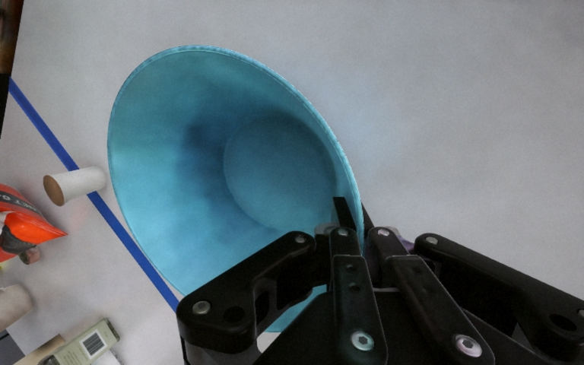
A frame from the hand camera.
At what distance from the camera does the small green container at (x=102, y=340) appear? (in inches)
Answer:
Roughly 17.0 inches.
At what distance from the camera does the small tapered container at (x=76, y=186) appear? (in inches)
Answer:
Roughly 11.7 inches.
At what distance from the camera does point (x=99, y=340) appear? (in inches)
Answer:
Roughly 16.9 inches.
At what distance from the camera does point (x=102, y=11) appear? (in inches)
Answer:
Roughly 9.7 inches.
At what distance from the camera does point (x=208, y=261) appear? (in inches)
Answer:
Roughly 8.8 inches.
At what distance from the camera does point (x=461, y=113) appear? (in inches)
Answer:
Roughly 6.1 inches.
